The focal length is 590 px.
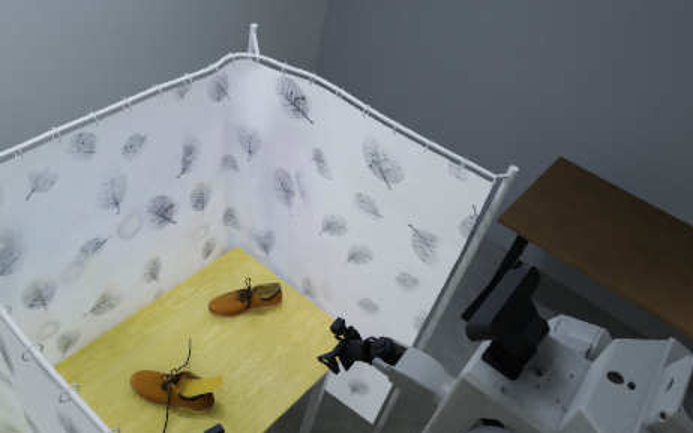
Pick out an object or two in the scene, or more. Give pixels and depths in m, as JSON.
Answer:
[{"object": "yellow insole", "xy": [204, 385], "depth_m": 1.673}]

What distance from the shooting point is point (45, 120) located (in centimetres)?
246.4

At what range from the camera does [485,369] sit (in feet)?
3.005

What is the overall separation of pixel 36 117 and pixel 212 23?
3.335 feet

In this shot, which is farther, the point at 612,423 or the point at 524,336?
the point at 524,336

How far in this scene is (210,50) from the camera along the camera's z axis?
308.6 centimetres

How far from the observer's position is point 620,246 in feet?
9.088

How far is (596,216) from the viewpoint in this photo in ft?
9.535

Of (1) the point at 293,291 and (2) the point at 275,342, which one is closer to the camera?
(2) the point at 275,342

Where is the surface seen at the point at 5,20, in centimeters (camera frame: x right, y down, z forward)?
(-125.0, -71.9, 210.2)

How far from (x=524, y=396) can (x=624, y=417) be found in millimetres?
137

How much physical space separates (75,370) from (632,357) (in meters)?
1.514

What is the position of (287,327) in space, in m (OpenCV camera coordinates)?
(-0.207, 0.386, 2.010)

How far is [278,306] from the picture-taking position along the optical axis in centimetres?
205.0

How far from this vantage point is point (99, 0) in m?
2.388

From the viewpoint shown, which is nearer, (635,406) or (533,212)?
(635,406)

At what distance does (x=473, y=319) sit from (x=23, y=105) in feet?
7.178

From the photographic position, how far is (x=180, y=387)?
1.666 metres
